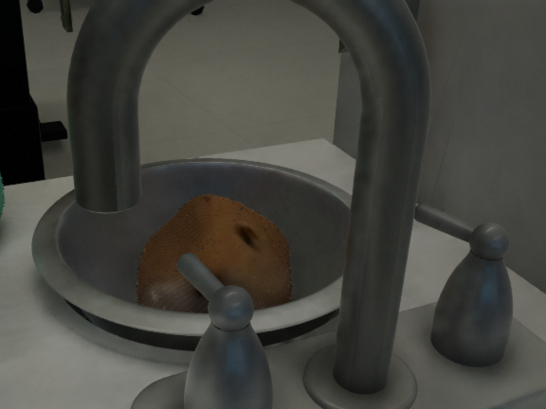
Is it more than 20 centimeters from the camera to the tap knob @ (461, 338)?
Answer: yes
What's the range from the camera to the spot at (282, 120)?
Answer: I'd say 177.9 centimeters.
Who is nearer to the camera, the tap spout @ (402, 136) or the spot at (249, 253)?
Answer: The tap spout @ (402, 136).
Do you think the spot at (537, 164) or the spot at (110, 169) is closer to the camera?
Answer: The spot at (110, 169) is nearer.
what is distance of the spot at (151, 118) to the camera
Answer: Maybe 174.0 centimeters.
